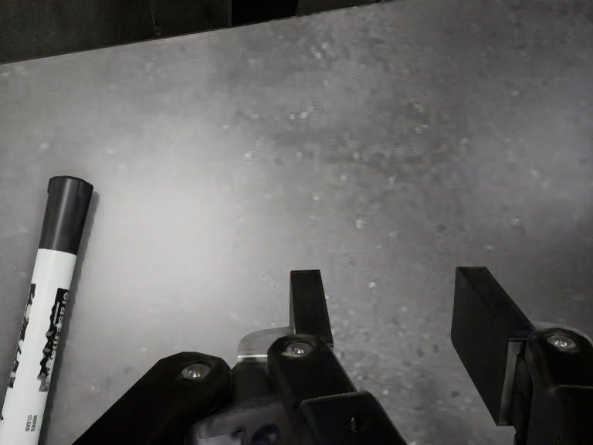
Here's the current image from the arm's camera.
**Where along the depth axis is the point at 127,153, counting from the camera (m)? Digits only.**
0.313

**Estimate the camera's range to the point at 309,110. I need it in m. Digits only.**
0.324

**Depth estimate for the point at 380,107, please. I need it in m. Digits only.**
0.327

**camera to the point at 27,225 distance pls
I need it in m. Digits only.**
0.302

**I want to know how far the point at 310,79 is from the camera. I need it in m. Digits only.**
0.327

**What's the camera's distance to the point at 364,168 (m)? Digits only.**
0.321

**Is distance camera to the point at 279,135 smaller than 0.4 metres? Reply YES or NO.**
YES

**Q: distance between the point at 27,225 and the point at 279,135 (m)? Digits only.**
0.122

